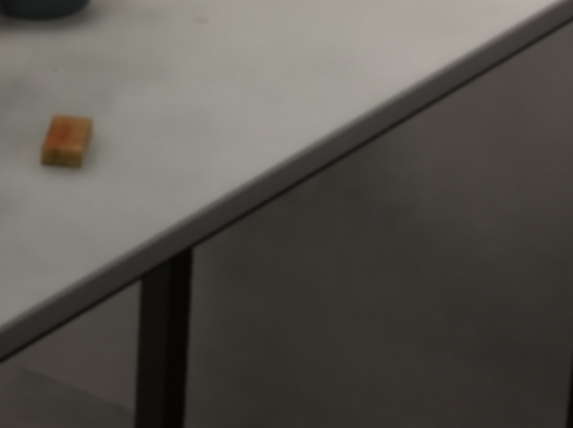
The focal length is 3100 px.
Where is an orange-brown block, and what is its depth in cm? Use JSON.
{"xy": [66, 136], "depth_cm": 222.4}
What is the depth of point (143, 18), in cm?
246.6
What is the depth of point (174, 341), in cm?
324.8
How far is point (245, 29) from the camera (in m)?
2.451
